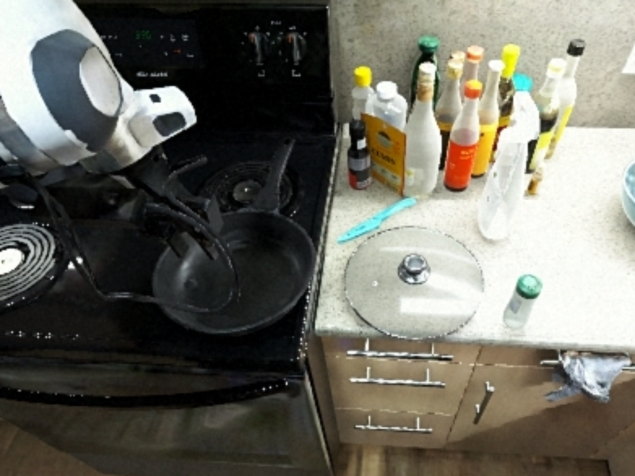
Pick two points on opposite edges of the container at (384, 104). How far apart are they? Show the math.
Real size ~ 8.2 cm
Opposite edges: (370, 97), (405, 115)
Apparent size = sqrt((405 - 370)**2 + (115 - 97)**2) = 39 px
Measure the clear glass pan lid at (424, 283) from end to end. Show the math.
Real size ~ 26.2 cm
Opposite edges: (344, 283), (483, 283)
Apparent size = 483 - 344 = 139 px
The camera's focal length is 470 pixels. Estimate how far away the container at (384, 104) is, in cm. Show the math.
Distance = focal length * real size / apparent size = 470 * 8.2 / 39 = 98.8 cm
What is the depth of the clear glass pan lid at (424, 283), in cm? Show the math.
Distance = focal length * real size / apparent size = 470 * 26.2 / 139 = 88.6 cm
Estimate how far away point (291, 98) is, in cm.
103.9
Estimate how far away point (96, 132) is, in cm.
37.5
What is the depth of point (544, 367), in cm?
97.5
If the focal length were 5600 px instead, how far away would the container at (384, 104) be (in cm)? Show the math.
Distance = focal length * real size / apparent size = 5600 * 8.2 / 39 = 1177.4 cm
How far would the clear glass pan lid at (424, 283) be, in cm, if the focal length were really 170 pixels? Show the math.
Distance = focal length * real size / apparent size = 170 * 26.2 / 139 = 32.0 cm
